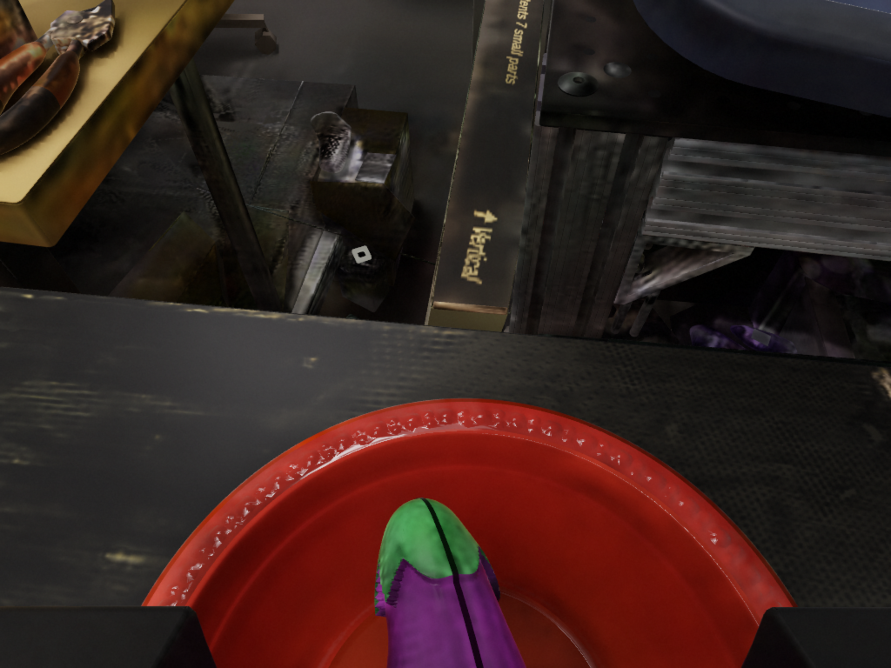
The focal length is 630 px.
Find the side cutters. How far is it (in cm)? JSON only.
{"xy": [74, 42], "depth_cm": 34.5}
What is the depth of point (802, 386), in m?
0.253
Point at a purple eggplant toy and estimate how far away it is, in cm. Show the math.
Position in the image: (421, 545)
Endpoints: (375, 582), (497, 582)
Size in the image = 497 - 375 = 122 px
Real size ~ 2.9 cm
Depth = focal length * real size / size in the image = 630 * 2.9 / 122 = 15.0 cm
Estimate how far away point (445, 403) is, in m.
0.192
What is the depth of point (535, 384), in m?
0.255
